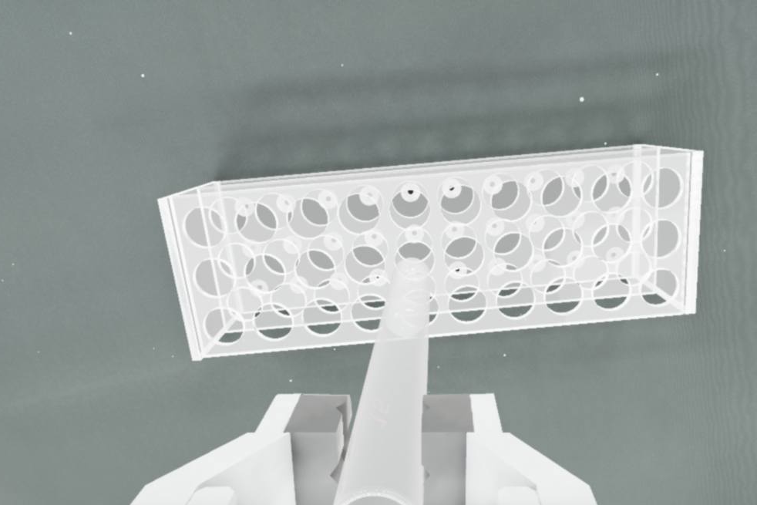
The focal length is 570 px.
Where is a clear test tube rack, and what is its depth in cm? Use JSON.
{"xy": [303, 265], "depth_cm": 30.8}
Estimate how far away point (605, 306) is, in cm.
36.3
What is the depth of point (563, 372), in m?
0.374
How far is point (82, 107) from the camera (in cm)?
31.8
